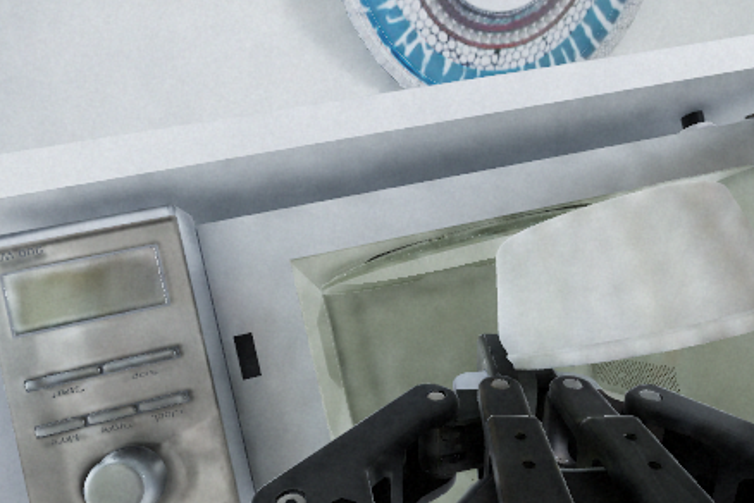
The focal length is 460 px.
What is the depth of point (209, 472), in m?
0.212
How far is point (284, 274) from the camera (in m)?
0.250
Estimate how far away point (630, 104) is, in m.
0.269
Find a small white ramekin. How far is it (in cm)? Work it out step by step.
Position in the image: (622, 260)
Opposite edges: (625, 194), (660, 352)
Span in the image = √((660 - 625)² + (352 - 194)²) = 162 px
Real span ≈ 4.3 cm
Depth = focal length × real span / span in the image = 460 × 4.3 / 162 = 12.2 cm
